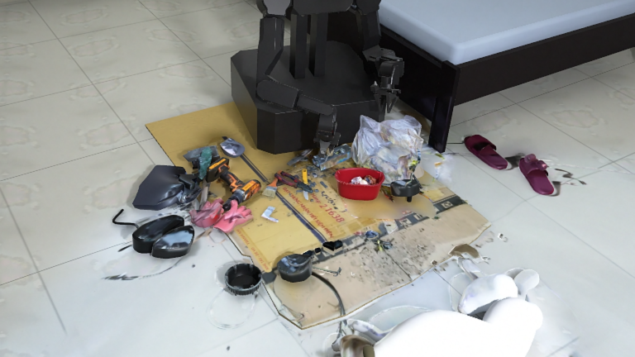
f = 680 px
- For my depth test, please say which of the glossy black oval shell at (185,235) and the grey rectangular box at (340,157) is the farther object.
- The grey rectangular box.
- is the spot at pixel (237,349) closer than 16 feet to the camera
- Yes.
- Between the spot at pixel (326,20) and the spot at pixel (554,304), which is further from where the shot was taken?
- The spot at pixel (326,20).
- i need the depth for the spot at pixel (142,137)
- Around 10.1 feet.
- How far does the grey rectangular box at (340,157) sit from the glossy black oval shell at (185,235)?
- Around 2.6 feet.
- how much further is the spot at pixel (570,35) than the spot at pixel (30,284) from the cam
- Around 2.9 feet.
